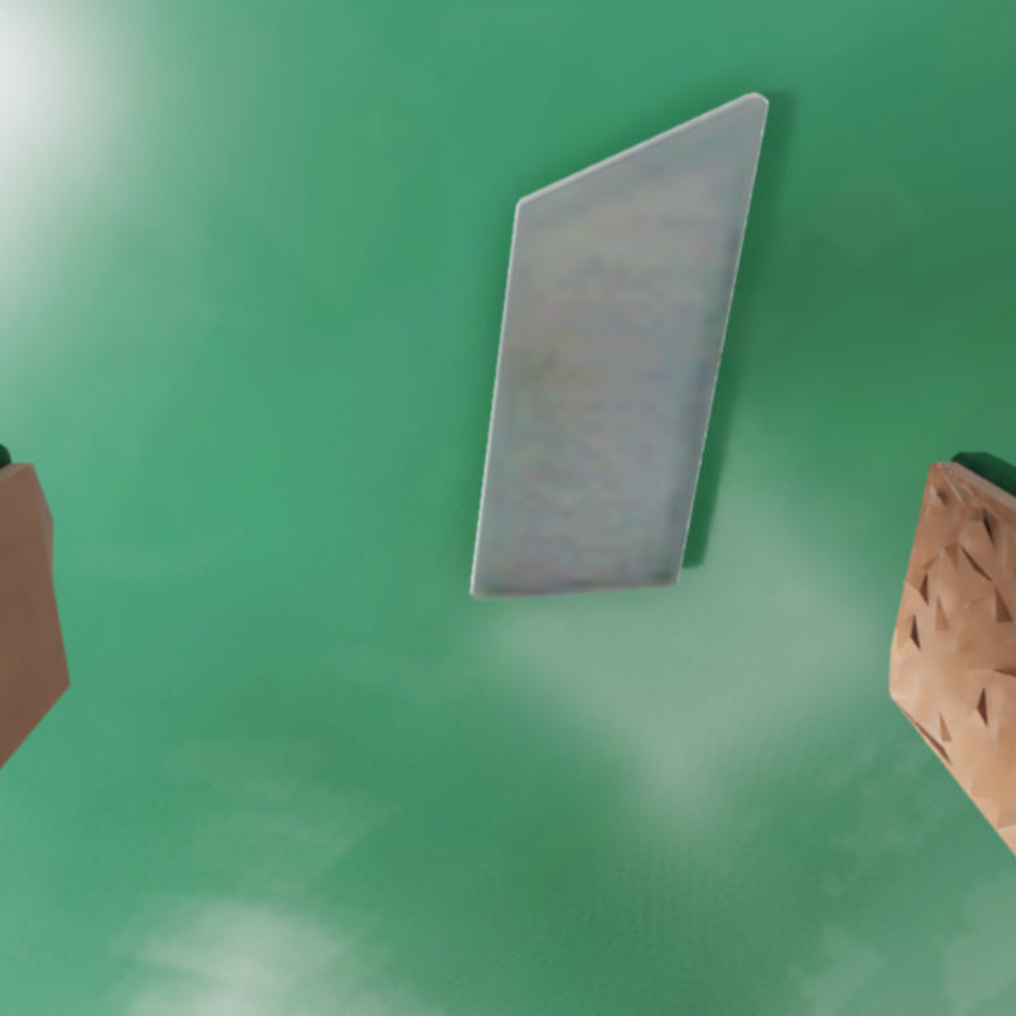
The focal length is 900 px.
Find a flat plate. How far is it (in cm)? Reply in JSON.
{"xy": [670, 236], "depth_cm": 12.6}
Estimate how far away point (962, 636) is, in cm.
7.9
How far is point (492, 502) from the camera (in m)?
0.148
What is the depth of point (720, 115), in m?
0.119
